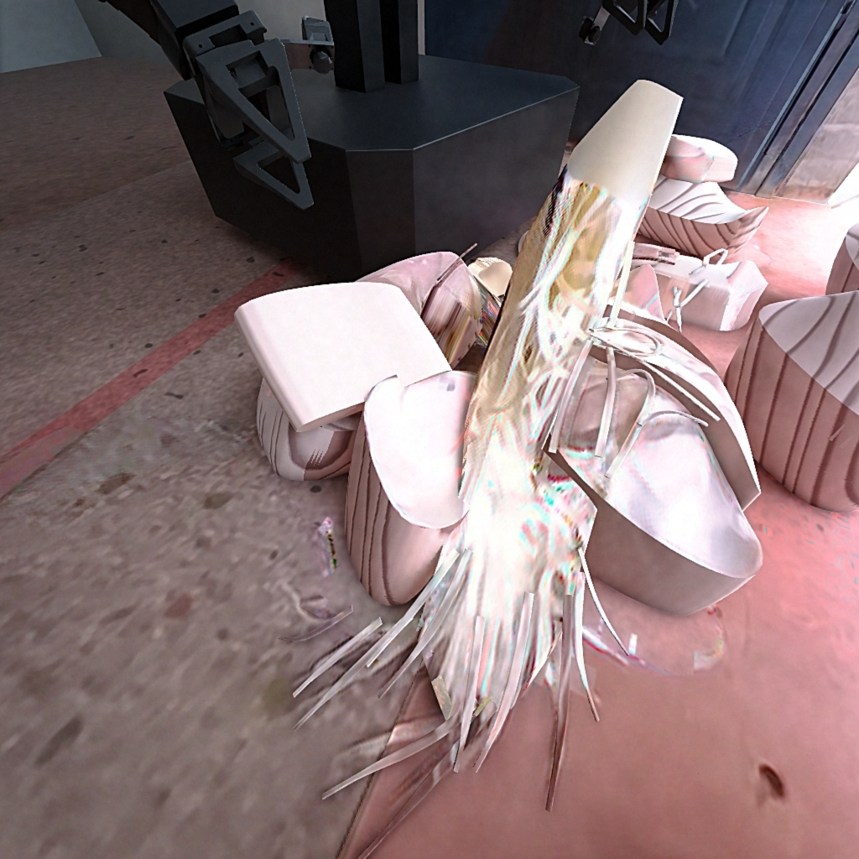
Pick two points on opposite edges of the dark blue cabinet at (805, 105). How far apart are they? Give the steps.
Actual size ~ 8.8 cm
Edges: (792, 96), (824, 119)
Size in the image = sqrt((824 - 792)**2 + (119 - 96)**2) = 39 px
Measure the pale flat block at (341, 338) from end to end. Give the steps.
Actual size ~ 17.9 cm
Edges: (262, 374), (413, 307)
Size in the image = sqrt((413 - 262)**2 + (374 - 307)**2) = 165 px
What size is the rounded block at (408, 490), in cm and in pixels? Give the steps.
Actual size ~ 21.9 cm
Edges: (404, 602), (413, 384)
Size in the image = sqrt((413 - 404)**2 + (602 - 384)**2) = 218 px
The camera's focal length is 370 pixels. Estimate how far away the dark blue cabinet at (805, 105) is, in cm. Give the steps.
Distance = focal length * actual size / size in the image = 370 * 8.8 / 39 = 83.5 cm
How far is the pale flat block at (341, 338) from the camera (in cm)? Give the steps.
Distance = focal length * actual size / size in the image = 370 * 17.9 / 165 = 40.1 cm
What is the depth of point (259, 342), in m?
0.372
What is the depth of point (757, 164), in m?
0.954
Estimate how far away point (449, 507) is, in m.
0.331
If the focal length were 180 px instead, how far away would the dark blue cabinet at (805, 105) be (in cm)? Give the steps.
Distance = focal length * actual size / size in the image = 180 * 8.8 / 39 = 40.6 cm
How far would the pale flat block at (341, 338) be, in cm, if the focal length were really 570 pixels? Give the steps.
Distance = focal length * actual size / size in the image = 570 * 17.9 / 165 = 61.8 cm
